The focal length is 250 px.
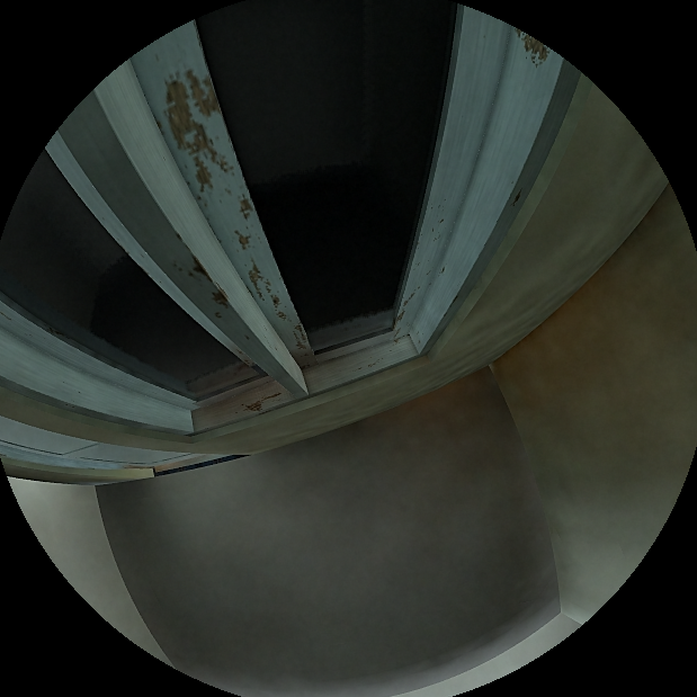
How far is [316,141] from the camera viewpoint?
22.1cm

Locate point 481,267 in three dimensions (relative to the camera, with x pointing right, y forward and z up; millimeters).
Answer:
(262, 428, 160)

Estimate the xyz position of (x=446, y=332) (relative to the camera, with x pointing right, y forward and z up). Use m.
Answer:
(0.290, 0.702, 0.047)

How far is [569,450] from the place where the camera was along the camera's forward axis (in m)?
1.10

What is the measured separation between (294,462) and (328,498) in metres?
0.36

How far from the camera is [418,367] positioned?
88.3cm

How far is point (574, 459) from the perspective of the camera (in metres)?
1.05

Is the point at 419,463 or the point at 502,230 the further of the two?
the point at 419,463

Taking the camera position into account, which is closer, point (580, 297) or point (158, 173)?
point (158, 173)

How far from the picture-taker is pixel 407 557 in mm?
1344

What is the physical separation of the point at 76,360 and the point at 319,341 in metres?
0.65

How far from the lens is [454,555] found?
51.79 inches

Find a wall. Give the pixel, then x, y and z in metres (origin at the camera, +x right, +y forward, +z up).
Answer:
(546, 261), at (0.474, 0.442, 0.207)

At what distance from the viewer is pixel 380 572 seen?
1.30 meters

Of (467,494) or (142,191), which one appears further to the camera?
(467,494)

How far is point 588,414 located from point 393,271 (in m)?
1.45

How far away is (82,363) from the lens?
12.58 inches

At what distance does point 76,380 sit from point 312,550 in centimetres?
180.1
